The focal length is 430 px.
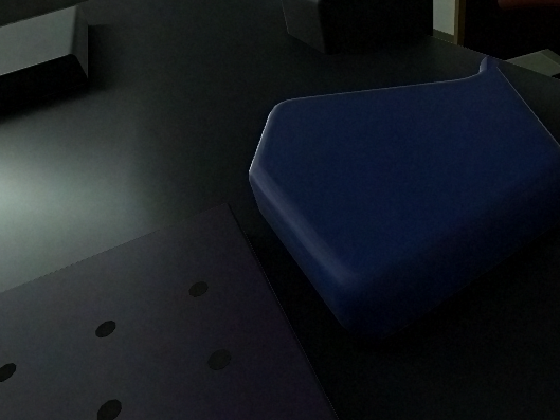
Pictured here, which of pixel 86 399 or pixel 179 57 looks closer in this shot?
pixel 86 399

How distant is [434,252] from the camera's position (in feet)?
0.31

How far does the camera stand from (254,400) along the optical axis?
0.09 metres

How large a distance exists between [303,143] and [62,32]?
13.99 inches

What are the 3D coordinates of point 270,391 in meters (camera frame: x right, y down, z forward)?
(-0.002, 0.038, 0.086)

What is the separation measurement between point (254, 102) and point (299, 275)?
14.2 centimetres

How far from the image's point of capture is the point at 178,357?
0.10 meters

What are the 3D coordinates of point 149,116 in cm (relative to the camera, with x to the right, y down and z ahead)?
(-7.5, -5.3, 26.3)

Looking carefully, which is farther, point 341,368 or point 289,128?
point 289,128

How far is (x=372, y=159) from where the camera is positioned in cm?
12.8

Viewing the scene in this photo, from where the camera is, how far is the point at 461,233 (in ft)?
0.32

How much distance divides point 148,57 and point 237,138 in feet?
0.65

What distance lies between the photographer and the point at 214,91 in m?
0.27

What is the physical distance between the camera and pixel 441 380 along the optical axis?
9.1 centimetres

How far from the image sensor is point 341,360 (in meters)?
0.10

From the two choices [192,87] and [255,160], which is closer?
[255,160]

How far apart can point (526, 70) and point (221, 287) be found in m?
0.18
